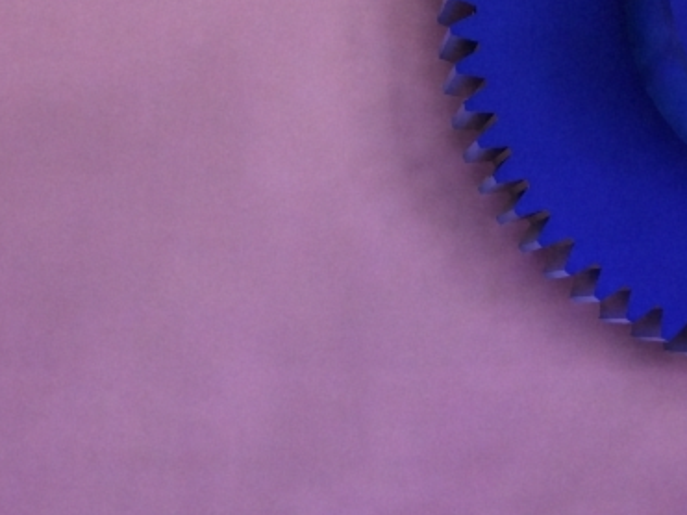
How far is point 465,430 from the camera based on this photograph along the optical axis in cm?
11.3

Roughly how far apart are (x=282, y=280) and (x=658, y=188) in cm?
3.4

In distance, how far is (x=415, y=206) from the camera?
11.4 cm

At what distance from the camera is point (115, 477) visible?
0.11 metres

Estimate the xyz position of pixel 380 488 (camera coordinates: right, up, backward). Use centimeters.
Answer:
(0.3, -2.1, -11.3)

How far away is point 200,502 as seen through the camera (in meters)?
0.11

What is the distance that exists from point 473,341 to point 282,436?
19 millimetres

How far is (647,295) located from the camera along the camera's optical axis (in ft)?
0.34

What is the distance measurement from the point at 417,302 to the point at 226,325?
1.7 cm

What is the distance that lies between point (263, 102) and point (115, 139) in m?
0.01

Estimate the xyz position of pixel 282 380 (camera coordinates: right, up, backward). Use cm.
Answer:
(-0.6, -1.1, -11.3)

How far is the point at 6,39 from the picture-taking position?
11.4cm

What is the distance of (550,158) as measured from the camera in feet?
0.34

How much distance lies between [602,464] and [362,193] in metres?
0.03

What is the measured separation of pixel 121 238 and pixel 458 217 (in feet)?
0.10

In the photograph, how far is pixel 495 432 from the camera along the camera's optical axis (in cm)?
11.4

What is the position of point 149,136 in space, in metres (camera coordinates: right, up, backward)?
(-0.018, 0.011, -0.114)

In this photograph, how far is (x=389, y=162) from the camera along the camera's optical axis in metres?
0.11
